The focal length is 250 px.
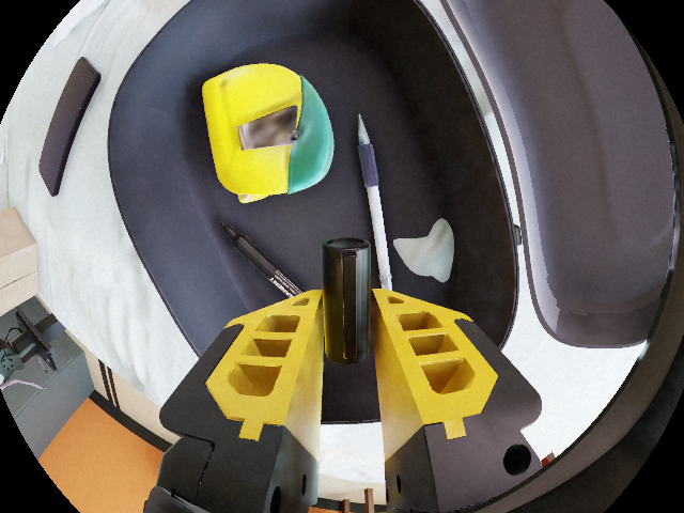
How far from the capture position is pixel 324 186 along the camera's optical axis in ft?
0.561

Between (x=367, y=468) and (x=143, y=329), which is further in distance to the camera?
(x=367, y=468)

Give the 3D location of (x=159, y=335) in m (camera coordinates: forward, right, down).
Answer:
(0.223, -0.205, 0.088)

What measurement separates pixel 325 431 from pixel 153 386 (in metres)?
0.245

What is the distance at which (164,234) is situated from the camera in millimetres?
138

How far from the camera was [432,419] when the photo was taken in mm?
34

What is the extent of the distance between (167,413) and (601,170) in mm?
204

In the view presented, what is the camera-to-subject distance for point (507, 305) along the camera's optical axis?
0.435 ft

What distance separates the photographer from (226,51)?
0.128m

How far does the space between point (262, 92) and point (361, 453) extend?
41.8cm

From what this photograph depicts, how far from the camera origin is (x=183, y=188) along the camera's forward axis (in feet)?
0.539

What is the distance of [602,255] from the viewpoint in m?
0.102

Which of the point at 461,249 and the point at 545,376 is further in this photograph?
the point at 545,376

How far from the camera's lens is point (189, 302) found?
0.476 ft

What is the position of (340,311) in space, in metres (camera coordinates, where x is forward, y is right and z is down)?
(0.081, -0.001, 0.018)

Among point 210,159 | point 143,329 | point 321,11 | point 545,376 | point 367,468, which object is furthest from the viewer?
point 367,468

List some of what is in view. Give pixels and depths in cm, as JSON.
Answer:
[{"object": "black marker pen", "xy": [268, 269], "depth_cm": 17.7}, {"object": "black marker cap", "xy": [346, 310], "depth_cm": 7.7}]

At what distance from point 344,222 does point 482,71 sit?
0.131 meters
